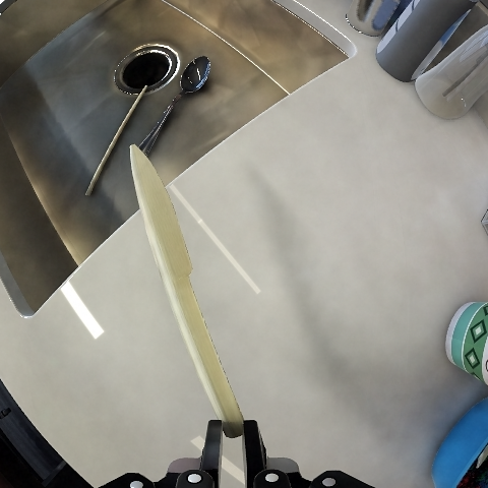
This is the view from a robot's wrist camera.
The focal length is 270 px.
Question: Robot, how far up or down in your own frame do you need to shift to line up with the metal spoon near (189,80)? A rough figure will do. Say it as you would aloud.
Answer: Up thirty-six centimetres.

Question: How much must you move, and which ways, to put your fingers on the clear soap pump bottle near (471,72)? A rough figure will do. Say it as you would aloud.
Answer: Right twenty centimetres, up twenty-three centimetres, forward one centimetre.

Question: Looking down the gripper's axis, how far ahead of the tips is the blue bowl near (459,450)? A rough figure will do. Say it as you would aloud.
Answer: Three centimetres.

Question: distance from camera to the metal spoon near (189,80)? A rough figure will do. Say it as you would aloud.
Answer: Thirty-eight centimetres.

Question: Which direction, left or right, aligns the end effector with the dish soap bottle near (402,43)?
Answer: Right.

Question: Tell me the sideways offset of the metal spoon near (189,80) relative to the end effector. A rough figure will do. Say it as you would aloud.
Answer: Left seven centimetres.

